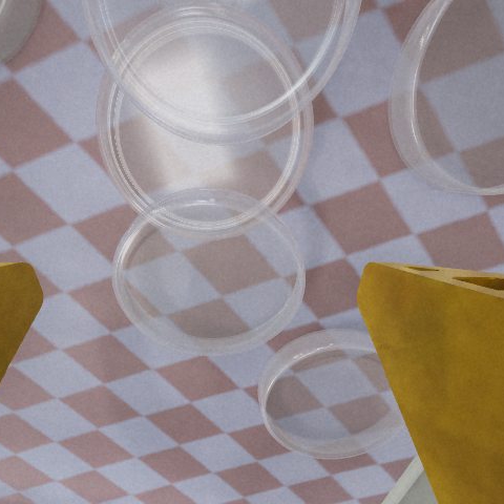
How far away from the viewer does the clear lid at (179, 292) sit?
Roughly 4.6 inches
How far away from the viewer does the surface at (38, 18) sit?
Roughly 4.0 inches
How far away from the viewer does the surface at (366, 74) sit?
Roughly 4.2 inches
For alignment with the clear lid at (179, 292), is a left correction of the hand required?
Yes
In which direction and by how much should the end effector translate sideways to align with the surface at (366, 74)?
Right: 2.6 inches
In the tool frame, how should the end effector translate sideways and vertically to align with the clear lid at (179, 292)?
Left: 0.5 inches; down: 1.1 inches
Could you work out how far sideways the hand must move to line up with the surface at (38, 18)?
Left: 2.5 inches
